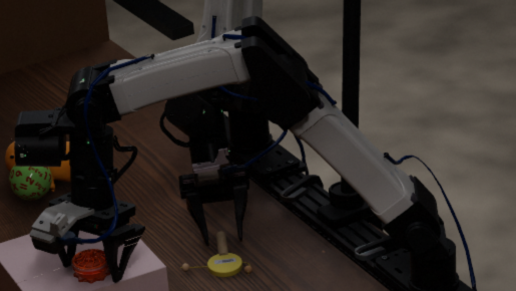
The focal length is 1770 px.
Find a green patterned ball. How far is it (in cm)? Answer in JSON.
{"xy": [25, 188], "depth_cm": 274.5}
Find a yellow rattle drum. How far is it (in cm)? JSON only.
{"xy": [220, 268], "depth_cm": 254.4}
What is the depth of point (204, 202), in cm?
263.8
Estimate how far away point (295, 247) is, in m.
2.595
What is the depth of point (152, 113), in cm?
300.7
